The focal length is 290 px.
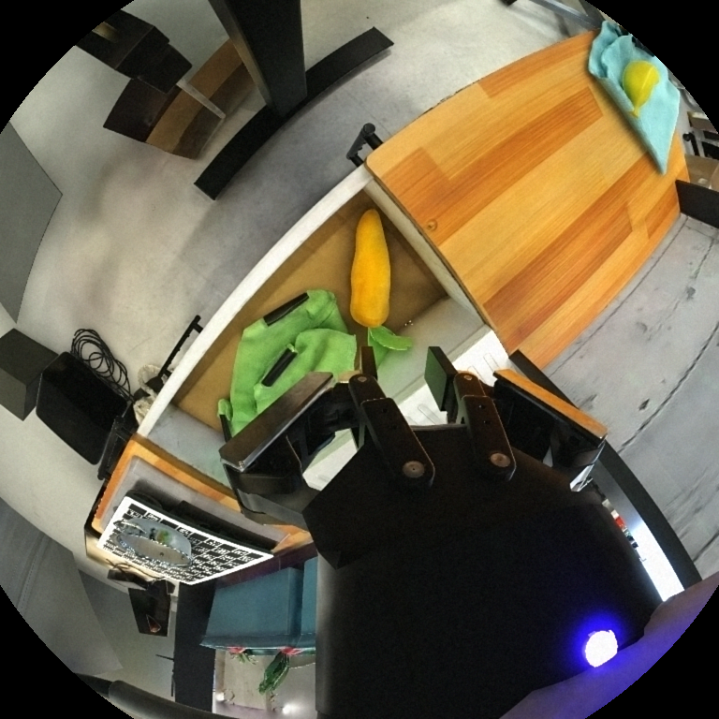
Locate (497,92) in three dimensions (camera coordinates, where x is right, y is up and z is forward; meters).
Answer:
(0.095, 0.185, 0.125)

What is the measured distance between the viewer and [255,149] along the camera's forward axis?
519 mm

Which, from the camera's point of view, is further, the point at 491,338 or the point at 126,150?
the point at 126,150

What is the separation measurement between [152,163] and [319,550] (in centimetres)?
88.6

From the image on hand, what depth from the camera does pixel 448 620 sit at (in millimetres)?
25

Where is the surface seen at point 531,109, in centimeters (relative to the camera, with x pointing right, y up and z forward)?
(12.6, 18.3, 13.1)

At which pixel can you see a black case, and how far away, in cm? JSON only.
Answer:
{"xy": [85, 432], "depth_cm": 69.1}

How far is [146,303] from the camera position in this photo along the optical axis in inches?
27.22

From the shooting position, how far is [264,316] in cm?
26.8

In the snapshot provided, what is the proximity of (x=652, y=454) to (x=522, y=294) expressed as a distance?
170 millimetres

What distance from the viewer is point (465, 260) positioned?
0.623 feet

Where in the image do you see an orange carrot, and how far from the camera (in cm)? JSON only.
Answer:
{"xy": [363, 304], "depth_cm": 25.1}

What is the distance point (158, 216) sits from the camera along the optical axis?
1.906 feet

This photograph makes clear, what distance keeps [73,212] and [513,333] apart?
110.7cm

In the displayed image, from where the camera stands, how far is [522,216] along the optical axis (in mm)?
176

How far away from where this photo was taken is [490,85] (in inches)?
4.83

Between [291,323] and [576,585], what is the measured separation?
0.284 meters

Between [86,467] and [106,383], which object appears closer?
[106,383]

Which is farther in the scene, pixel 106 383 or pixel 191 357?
pixel 106 383
